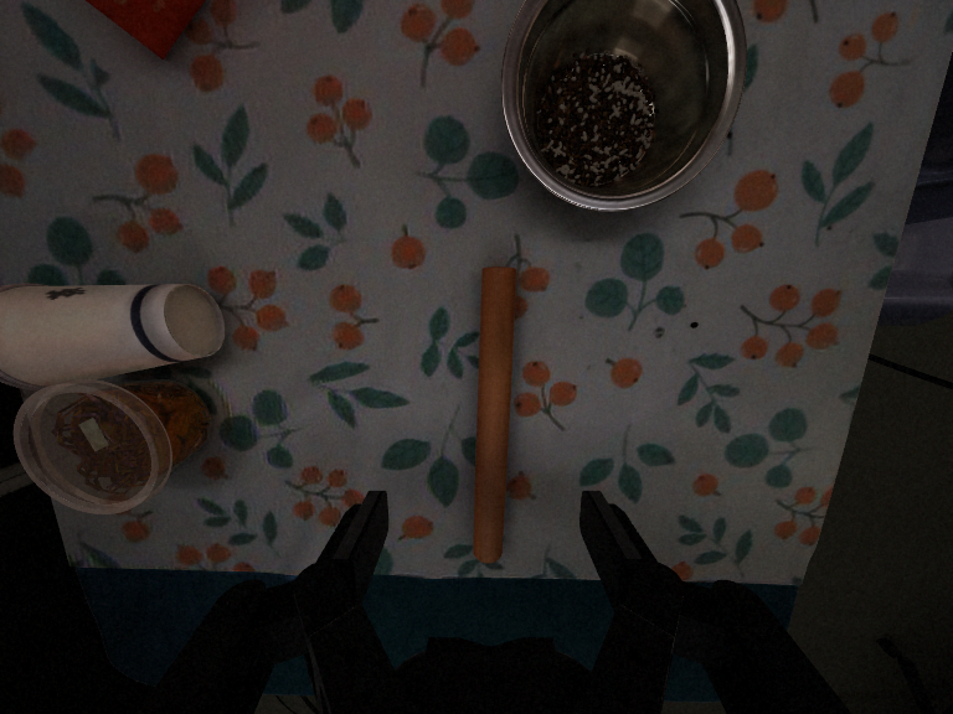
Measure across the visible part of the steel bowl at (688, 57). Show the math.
Physical span ≈ 13.3 cm
Opposite edges: (502, 105), (739, 105)
Span in pixels = 739 - 502 = 237 px
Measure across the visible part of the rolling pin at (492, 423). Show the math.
Physical span ≈ 23.8 cm
Opposite edges: (486, 562), (499, 266)
Span in pixels = √((499 - 486)² + (562 - 266)²) = 296 px
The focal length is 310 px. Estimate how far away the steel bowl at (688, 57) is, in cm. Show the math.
Distance = focal length × physical span / span in pixels = 310 × 13.3 / 237 = 17.4 cm
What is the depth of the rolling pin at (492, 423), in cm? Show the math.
Distance = focal length × physical span / span in pixels = 310 × 23.8 / 296 = 24.9 cm
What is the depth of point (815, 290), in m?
0.24
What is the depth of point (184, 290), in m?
0.22
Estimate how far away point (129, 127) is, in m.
0.22
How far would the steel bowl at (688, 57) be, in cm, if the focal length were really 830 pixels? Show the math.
Distance = focal length × physical span / span in pixels = 830 × 13.3 / 237 = 46.6 cm
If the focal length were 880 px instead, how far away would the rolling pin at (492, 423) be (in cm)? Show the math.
Distance = focal length × physical span / span in pixels = 880 × 23.8 / 296 = 70.8 cm
